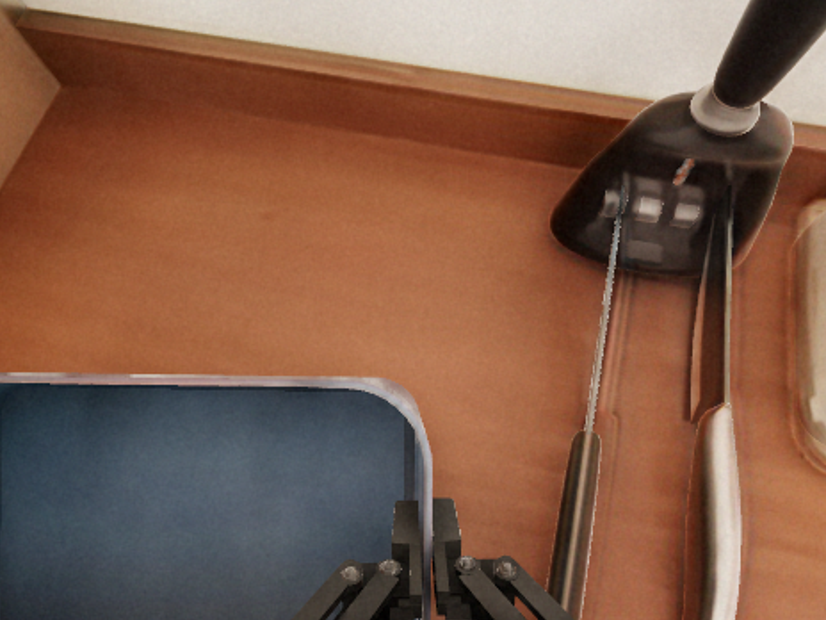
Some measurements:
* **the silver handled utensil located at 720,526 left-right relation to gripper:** right
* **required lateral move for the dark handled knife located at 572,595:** right
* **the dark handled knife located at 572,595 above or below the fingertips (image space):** below
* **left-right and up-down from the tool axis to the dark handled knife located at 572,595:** right: 7.0 cm, down: 8.2 cm
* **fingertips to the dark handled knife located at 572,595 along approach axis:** 4.2 cm
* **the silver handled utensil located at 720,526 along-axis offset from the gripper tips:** 5.8 cm
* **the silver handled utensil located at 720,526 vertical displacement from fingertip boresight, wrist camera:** down: 5.7 cm
